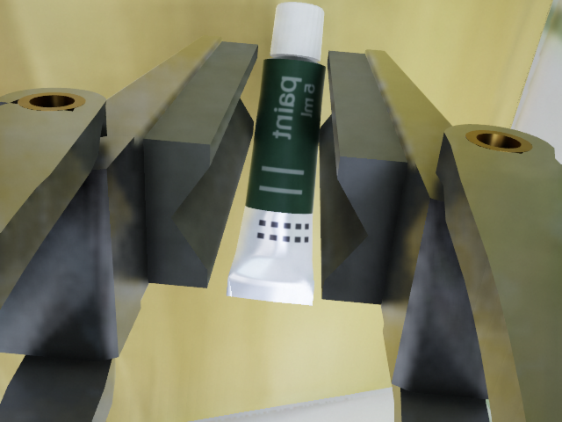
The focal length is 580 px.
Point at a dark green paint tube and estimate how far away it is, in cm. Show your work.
Location: (269, 218)
Endpoints: (269, 301), (296, 56)
Apparent span = sqrt((296 - 269)^2 + (301 - 56)^2) = 246 px
Actual span ≈ 5.3 cm
Depth = focal length * actual span / apparent span = 580 * 5.3 / 246 = 12.5 cm
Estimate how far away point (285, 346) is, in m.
0.30
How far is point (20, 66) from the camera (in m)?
0.18
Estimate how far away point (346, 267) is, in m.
0.07
